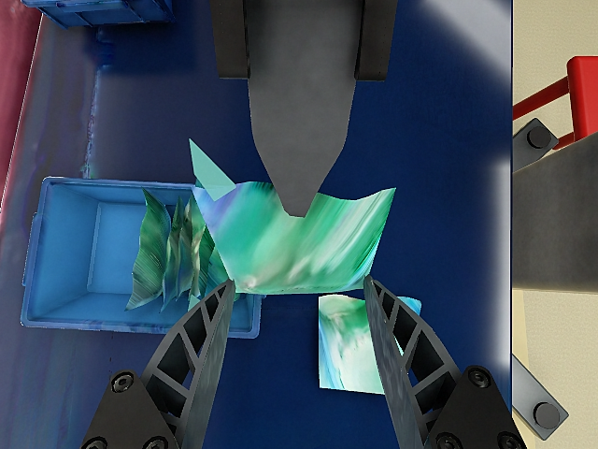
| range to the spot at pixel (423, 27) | 30.5 cm. |
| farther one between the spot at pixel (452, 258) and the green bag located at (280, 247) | The spot at pixel (452, 258). |
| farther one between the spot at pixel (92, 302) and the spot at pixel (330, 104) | The spot at pixel (92, 302). |
